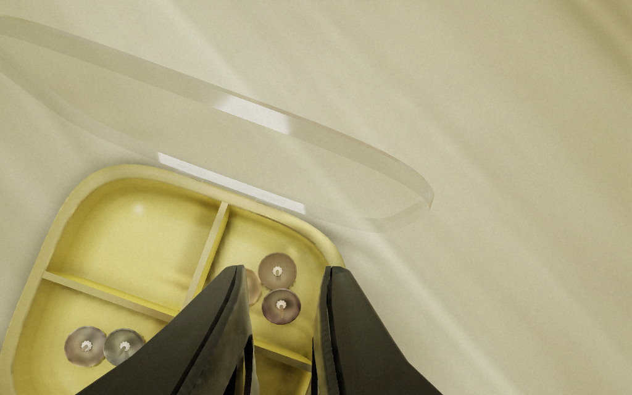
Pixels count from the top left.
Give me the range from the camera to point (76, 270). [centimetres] 15 centimetres.
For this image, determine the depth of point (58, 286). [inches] 6 inches.
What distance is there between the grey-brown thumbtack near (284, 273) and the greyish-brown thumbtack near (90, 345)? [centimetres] 5 centimetres.
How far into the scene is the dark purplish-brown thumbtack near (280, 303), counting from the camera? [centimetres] 15 centimetres.
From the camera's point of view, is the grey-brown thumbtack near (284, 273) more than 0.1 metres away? Yes.
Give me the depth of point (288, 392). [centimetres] 15 centimetres.
